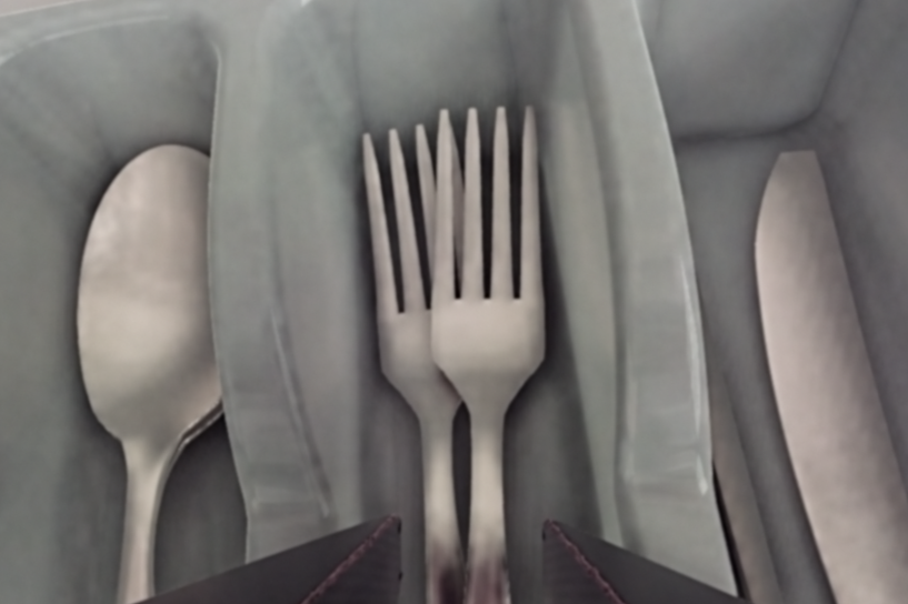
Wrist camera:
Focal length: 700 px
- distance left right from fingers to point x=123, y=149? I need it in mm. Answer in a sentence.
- The left/right displacement of point x=123, y=149 relative to the tool tip is 85 mm to the left.
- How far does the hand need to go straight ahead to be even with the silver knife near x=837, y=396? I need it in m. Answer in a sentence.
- Measured along the approach axis, the fingertips are short of the silver knife near x=837, y=396 by 0.032 m.
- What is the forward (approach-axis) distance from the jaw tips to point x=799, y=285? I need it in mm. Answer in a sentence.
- Along the tool axis, point x=799, y=285 sits beyond the tool tip by 45 mm.
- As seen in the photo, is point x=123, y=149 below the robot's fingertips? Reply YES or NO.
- NO.
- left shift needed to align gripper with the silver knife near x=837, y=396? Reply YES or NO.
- NO
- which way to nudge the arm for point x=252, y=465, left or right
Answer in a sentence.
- Point x=252, y=465 lies to the gripper's left.
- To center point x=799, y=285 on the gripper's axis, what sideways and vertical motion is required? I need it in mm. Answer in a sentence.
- The sideways and vertical offset from the gripper's axis to point x=799, y=285 is 66 mm to the right and 38 mm up.
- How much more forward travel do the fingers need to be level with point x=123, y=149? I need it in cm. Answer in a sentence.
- Point x=123, y=149 lies ahead of the gripper tips, along the gripper axis, by 5.6 cm.
